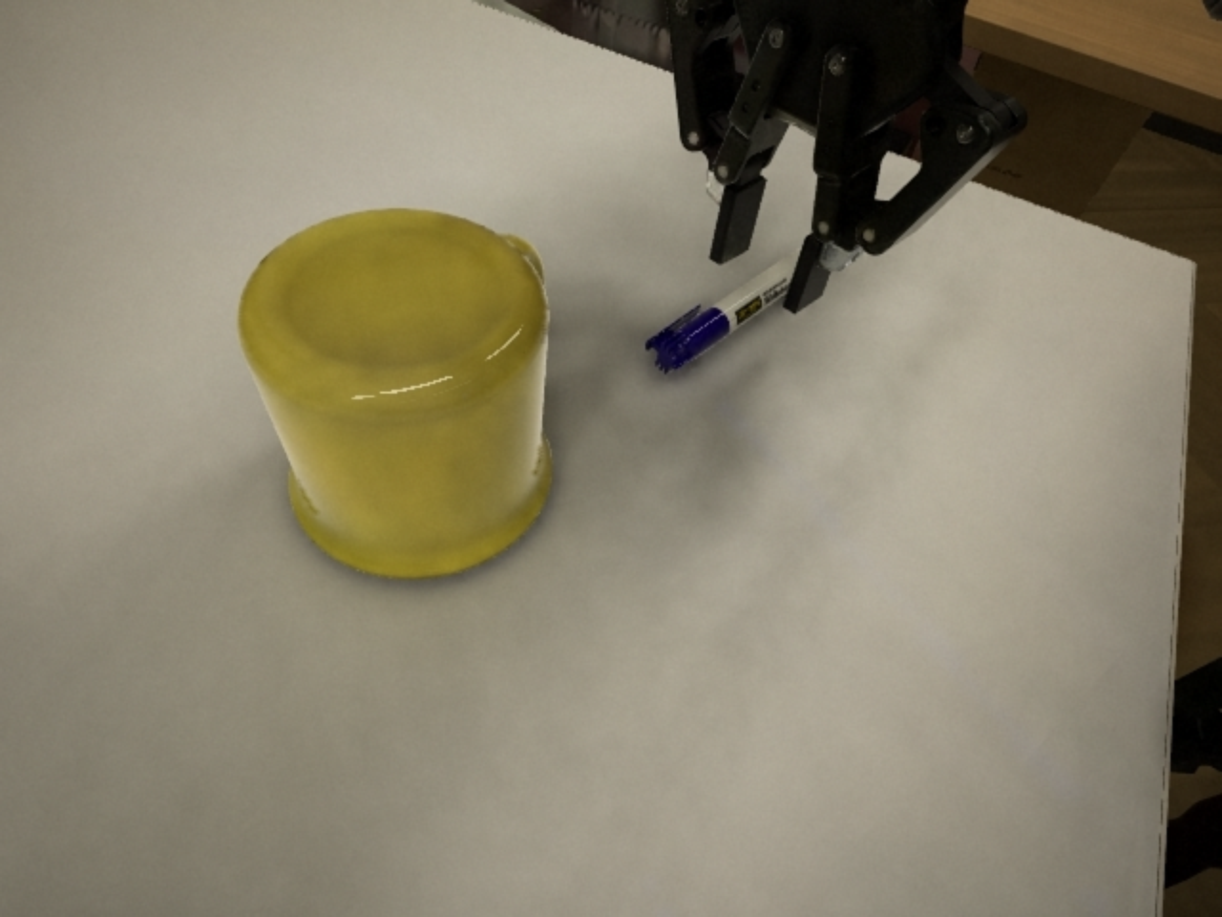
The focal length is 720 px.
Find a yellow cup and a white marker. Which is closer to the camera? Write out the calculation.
Yellow cup: pixel (369, 367), depth ≈ 18.7 cm
White marker: pixel (747, 297), depth ≈ 33.8 cm
Compare the depths: 18.7 < 33.8
Closer: yellow cup
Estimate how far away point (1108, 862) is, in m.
0.214
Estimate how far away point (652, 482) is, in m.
0.284
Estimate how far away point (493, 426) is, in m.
0.208
